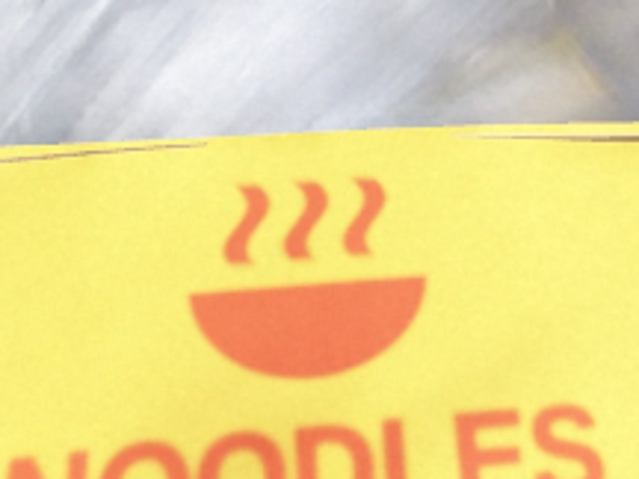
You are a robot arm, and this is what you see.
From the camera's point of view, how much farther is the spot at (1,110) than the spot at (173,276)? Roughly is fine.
0.07 metres.

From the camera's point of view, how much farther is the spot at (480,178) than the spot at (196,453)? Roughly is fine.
0.03 metres.

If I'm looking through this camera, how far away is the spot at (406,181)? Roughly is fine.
0.19 metres.

